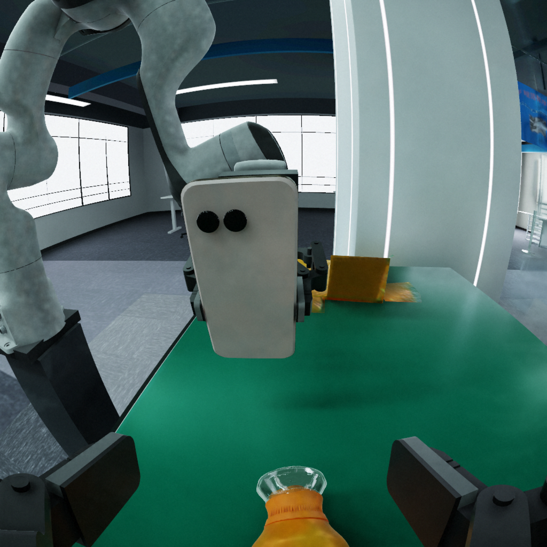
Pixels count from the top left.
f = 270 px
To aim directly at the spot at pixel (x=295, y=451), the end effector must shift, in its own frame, down.
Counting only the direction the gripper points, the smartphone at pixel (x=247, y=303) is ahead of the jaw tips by 5.0 inches.
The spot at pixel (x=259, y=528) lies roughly 7.9 inches from the fingertips.
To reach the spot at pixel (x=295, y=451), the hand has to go right.
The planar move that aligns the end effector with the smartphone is 0.6 inches to the left and 2.2 inches up.
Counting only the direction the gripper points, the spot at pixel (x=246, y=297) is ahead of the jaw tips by 4.8 inches.
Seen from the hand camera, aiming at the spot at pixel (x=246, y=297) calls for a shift up.
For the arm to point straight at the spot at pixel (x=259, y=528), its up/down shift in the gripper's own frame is 6.3 inches down.
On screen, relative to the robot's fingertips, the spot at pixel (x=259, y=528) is lower.
